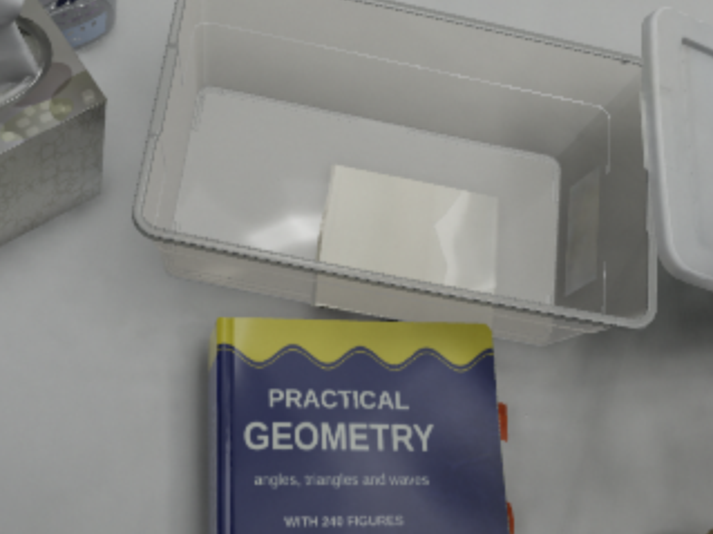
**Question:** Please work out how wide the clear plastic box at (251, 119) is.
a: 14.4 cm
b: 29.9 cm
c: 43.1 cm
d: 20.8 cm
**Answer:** d

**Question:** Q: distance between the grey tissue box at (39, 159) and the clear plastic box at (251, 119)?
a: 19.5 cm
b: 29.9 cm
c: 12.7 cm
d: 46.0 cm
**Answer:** a

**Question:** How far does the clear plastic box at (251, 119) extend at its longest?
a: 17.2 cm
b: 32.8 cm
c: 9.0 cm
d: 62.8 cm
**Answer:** b

